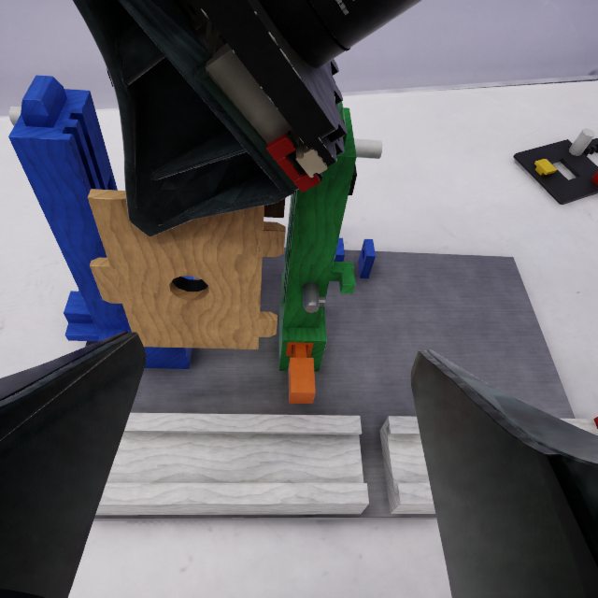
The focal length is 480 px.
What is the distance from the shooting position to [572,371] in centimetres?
39.7

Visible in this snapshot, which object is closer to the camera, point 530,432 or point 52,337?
point 530,432

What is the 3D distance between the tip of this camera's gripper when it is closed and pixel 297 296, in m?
0.165

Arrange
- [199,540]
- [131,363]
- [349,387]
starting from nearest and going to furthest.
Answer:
[131,363], [199,540], [349,387]

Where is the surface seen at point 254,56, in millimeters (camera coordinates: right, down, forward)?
(-11, -63, 123)

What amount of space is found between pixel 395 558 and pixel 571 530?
10.81 inches

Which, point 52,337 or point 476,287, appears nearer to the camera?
point 52,337

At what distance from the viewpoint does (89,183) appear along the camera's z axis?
236mm

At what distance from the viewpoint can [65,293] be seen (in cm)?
40.0

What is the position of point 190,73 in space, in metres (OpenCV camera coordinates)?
(-0.031, -0.063, 0.134)

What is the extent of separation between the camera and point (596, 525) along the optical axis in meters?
0.062

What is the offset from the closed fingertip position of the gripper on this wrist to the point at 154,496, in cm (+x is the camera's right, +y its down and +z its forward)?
(-7.6, 10.4, 13.8)

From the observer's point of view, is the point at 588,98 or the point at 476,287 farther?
the point at 588,98

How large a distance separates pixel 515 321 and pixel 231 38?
0.366 metres

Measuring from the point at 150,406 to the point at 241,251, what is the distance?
0.167m

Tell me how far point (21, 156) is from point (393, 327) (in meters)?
0.287

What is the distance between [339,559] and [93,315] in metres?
0.222

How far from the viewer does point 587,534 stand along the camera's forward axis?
61 millimetres

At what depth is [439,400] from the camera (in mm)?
120

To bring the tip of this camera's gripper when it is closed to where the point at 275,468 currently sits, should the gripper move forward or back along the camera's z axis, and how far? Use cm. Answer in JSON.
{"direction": "forward", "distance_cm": 16.1}

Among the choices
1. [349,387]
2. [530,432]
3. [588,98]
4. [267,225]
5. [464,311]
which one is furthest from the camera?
[588,98]

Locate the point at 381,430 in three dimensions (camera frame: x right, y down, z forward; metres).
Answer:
(0.058, 0.093, 0.338)

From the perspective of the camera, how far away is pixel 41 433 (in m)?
0.096

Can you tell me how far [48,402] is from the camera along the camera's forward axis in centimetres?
9.8

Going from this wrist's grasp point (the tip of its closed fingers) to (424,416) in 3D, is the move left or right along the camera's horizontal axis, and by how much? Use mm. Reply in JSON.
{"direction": "right", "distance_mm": 43}

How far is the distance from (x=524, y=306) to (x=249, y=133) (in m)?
0.357

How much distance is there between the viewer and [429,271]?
17.26 inches
